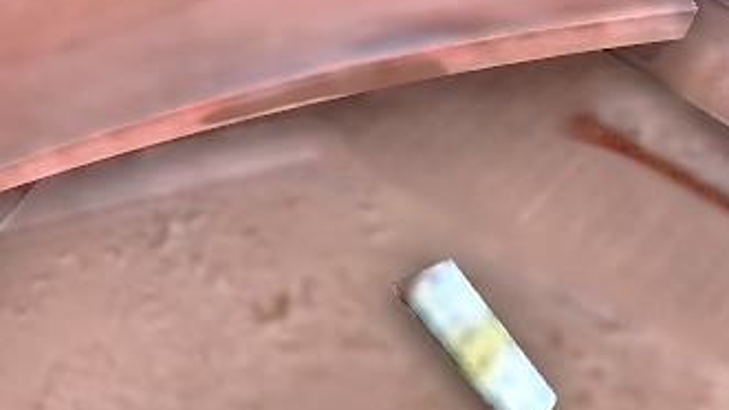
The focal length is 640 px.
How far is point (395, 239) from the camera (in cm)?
13.9
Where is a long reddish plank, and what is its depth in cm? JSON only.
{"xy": [335, 9], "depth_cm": 10.7}
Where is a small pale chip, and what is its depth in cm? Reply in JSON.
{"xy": [443, 283], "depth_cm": 13.1}
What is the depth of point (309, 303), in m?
0.14
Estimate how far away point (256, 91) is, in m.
0.11
